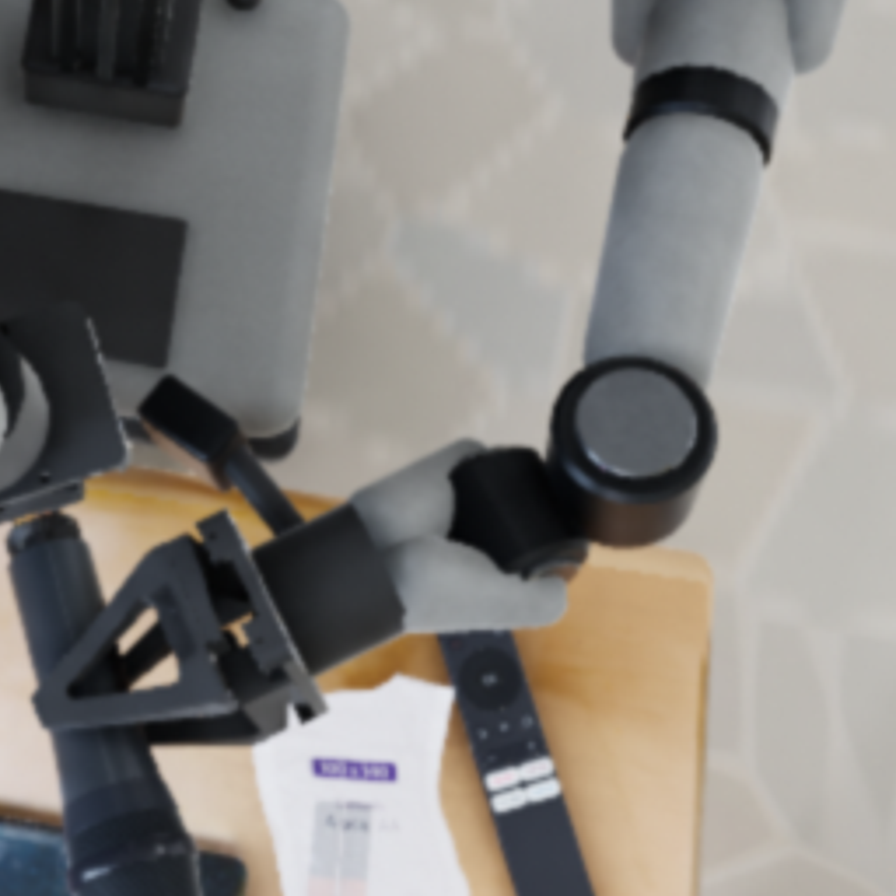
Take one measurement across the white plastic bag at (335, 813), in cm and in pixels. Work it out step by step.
Physical size ~ 8.8 cm
Edges: (269, 826), (436, 795)
Size in pixels = sqrt((436 - 269)**2 + (826 - 795)**2) = 170 px
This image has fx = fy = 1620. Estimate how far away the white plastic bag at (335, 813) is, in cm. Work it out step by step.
Depth = focal length * physical size / size in pixels = 1620 * 8.8 / 170 = 83.9 cm
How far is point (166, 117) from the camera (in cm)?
155.2
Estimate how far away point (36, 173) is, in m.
1.555
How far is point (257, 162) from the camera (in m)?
1.582
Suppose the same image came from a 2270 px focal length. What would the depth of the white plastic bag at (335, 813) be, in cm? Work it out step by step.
Depth = focal length * physical size / size in pixels = 2270 * 8.8 / 170 = 117.5 cm
